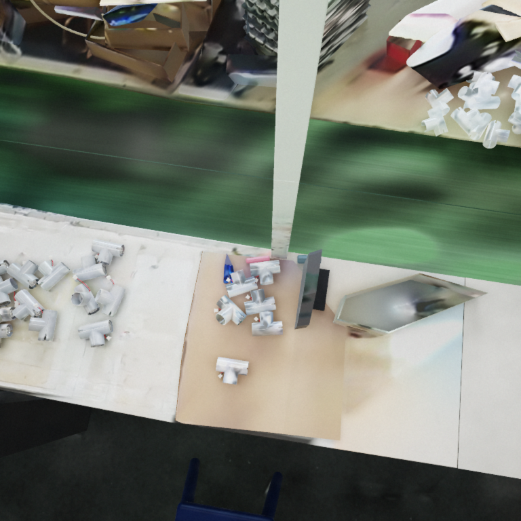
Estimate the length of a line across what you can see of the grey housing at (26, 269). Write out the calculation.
Actual size ≈ 5.6 cm
Endpoints: (18, 281), (33, 262)
Size in pixels = √((33 - 18)² + (281 - 262)²) = 24 px
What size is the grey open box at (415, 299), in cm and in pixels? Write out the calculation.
Actual size ≈ 31.8 cm
Endpoints: (335, 323), (464, 285)
Size in pixels = √((464 - 335)² + (323 - 285)²) = 134 px
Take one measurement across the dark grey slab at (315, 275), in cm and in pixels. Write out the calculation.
Actual size ≈ 16.8 cm
Endpoints: (308, 324), (319, 249)
Size in pixels = √((319 - 308)² + (324 - 249)²) = 76 px
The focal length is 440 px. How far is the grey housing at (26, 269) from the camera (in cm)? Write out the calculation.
Depth = focal length × actual size / size in pixels = 440 × 5.6 / 24 = 102.7 cm
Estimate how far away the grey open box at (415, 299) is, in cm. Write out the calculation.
Depth = focal length × actual size / size in pixels = 440 × 31.8 / 134 = 104.4 cm
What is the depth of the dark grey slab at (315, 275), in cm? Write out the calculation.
Depth = focal length × actual size / size in pixels = 440 × 16.8 / 76 = 97.3 cm
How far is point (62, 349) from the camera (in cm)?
106.6
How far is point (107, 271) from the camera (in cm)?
111.4
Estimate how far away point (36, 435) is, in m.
1.321
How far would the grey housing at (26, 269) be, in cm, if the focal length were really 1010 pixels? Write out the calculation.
Depth = focal length × actual size / size in pixels = 1010 × 5.6 / 24 = 235.7 cm
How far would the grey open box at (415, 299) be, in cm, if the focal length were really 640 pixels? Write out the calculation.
Depth = focal length × actual size / size in pixels = 640 × 31.8 / 134 = 151.9 cm
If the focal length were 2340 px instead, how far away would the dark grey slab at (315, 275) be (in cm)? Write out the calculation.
Depth = focal length × actual size / size in pixels = 2340 × 16.8 / 76 = 517.3 cm
